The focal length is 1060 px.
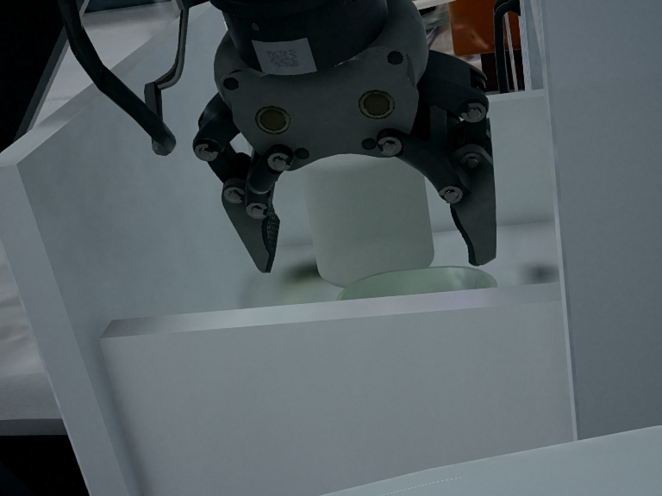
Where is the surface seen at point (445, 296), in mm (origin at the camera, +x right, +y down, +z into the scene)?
(40, 17, 376)

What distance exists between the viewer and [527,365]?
370 millimetres

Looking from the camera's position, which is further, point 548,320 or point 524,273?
point 524,273

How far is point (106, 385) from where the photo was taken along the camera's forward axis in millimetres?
397

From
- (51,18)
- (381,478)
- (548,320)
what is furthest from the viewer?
(51,18)

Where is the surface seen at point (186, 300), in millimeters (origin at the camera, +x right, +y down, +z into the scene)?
(-67, 24, 495)

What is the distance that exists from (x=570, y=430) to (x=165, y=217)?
0.679 ft

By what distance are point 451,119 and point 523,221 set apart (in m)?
0.204

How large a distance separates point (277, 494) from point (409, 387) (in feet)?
0.233

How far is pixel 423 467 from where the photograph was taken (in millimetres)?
393

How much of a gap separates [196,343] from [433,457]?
9.7 centimetres

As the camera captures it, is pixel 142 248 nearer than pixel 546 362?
No

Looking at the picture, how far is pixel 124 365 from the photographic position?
1.290 ft

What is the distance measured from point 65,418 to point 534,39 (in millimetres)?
354

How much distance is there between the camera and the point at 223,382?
1.280 feet

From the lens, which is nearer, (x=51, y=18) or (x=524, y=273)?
(x=524, y=273)

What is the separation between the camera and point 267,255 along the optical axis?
0.453 meters

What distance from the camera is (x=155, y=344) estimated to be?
1.271 ft

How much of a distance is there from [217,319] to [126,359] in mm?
37

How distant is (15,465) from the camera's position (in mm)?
799

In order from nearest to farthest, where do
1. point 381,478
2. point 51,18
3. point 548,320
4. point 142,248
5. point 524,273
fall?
1. point 548,320
2. point 381,478
3. point 142,248
4. point 524,273
5. point 51,18

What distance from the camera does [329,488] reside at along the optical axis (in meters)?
0.403

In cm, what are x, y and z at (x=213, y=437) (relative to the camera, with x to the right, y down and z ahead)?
(-4.4, 7.1, 40.1)
